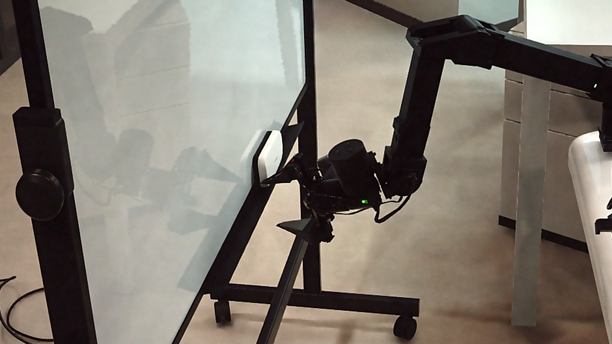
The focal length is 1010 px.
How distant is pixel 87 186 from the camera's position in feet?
3.49

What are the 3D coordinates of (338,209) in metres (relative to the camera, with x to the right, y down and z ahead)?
(0.055, 0.063, 1.707)

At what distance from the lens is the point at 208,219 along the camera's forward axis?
1.52 metres

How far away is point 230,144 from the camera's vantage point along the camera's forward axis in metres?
1.62

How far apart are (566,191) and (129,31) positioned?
1799 mm

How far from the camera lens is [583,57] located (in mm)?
1655

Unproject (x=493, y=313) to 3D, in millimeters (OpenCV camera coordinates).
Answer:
(470, 354, 2535)

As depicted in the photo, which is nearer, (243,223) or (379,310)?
(243,223)

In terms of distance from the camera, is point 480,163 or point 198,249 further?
point 480,163

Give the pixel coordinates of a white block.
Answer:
(273, 150)

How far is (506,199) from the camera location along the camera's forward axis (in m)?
2.84

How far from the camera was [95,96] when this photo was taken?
107.0 centimetres

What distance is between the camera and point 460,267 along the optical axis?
2721mm

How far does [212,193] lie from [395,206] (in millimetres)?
1546

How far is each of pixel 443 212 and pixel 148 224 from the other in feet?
5.99

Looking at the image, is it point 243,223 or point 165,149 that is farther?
point 243,223

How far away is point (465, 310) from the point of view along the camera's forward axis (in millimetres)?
2551

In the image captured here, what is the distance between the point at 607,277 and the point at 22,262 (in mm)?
1905

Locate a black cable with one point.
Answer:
[12,332]
